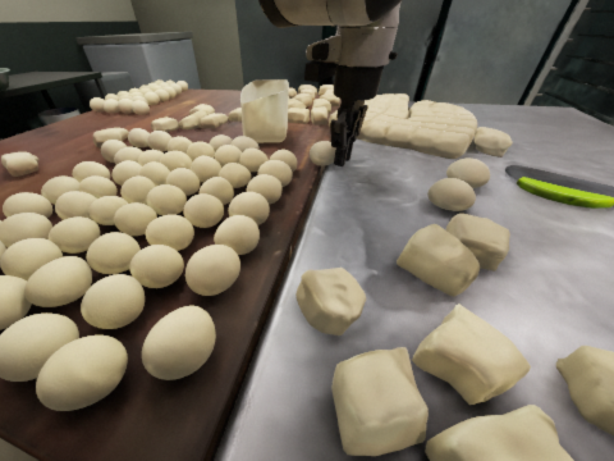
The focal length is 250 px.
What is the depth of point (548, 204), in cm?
39.5
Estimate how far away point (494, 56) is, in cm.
136.2
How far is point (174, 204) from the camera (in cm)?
39.4
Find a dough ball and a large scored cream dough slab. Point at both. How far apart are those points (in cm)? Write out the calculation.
Dough ball: at (169, 360), depth ≈ 19.3 cm
Large scored cream dough slab: at (439, 136), depth ≈ 53.6 cm
Gap in the image plane ≈ 52.6 cm
Depth gap = 53.6 - 19.3 = 34.3 cm
Total distance = sqrt(gap in the image plane^2 + depth gap^2) = sqrt(52.6^2 + 34.3^2) = 62.8 cm
